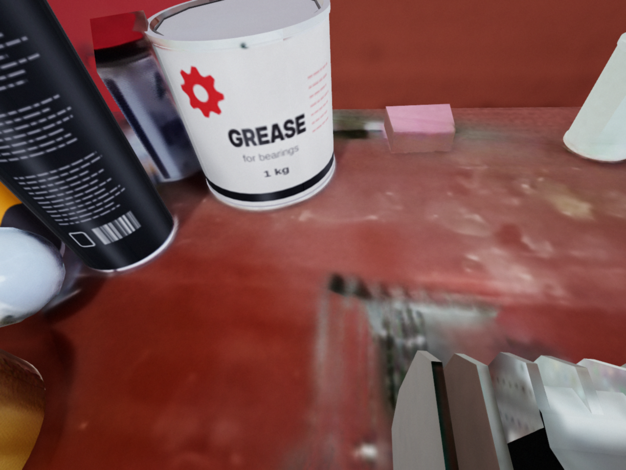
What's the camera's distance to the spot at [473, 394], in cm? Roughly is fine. It's about 7 centimeters away.
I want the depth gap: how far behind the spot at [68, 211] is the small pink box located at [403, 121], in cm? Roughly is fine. My estimate is 11 centimeters.
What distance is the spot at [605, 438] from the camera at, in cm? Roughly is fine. 6 centimeters from the camera.
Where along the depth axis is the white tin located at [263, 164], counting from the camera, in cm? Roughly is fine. Maybe 22 centimeters.
